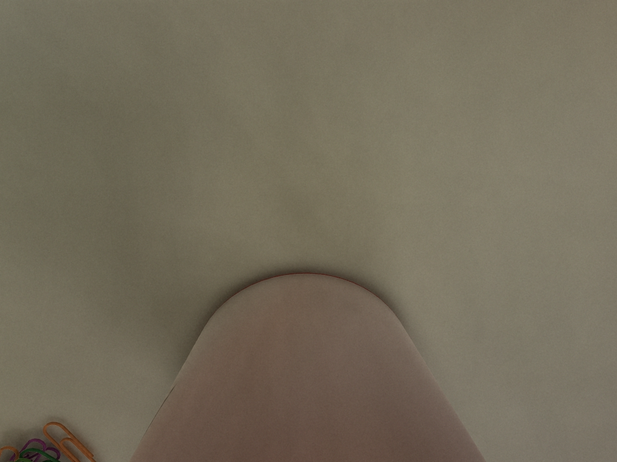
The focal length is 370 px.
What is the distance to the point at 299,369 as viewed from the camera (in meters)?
0.069

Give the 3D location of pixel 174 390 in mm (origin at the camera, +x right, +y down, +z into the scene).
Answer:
(-30, 37, 84)

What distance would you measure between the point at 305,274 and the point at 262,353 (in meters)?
0.045

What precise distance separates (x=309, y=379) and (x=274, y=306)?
3.3 cm

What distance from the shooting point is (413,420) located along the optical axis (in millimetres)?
61

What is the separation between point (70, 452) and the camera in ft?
0.460

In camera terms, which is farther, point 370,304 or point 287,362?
point 370,304

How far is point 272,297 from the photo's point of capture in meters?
0.104

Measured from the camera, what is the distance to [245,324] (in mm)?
93

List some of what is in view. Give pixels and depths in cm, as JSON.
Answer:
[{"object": "orange paper clip", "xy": [77, 446], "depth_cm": 13.9}]

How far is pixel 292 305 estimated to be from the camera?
0.316ft

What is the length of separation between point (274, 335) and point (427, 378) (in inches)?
1.44

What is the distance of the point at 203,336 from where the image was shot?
106mm

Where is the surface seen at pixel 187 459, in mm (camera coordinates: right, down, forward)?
(-18, 34, 54)

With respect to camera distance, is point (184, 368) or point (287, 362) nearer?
point (287, 362)

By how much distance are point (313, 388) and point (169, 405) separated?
0.111 feet

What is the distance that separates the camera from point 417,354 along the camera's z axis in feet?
0.315

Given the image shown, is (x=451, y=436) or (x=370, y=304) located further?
(x=370, y=304)
